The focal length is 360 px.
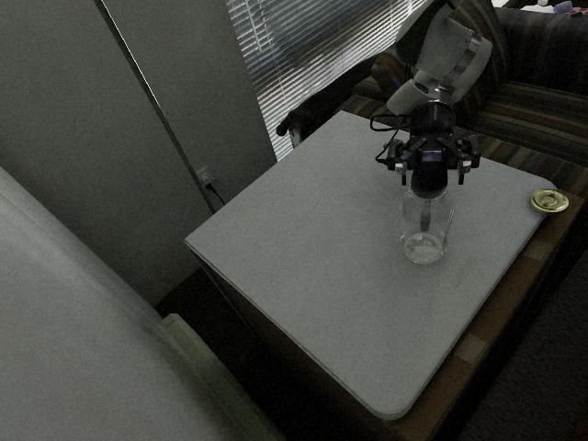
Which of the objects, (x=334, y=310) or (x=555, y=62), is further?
(x=555, y=62)

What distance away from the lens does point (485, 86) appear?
1268mm

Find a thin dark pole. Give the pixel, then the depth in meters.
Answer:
(152, 101), 0.790 meters

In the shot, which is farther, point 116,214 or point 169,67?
point 116,214

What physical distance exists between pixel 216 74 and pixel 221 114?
0.134 m

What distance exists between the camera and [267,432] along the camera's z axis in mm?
997

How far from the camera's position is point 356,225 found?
2.610ft

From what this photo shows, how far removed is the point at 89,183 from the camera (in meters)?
1.065

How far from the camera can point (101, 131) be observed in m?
1.025

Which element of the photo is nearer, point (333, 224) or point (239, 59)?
point (333, 224)

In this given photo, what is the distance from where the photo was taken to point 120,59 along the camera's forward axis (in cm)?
97.8

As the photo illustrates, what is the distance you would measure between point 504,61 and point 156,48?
47.09 inches

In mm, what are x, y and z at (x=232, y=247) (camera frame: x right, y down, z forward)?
(-140, 62, 833)

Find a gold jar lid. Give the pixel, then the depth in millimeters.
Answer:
[547,197], 723 millimeters

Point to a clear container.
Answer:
(429, 247)

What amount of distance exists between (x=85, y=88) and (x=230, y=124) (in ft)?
1.581

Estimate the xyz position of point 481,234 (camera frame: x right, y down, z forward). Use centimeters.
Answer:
(36.9, 2.8, 71.3)

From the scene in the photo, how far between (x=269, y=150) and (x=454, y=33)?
95.9 cm

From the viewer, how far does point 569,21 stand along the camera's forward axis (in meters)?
1.237

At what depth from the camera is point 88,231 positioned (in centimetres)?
112.7
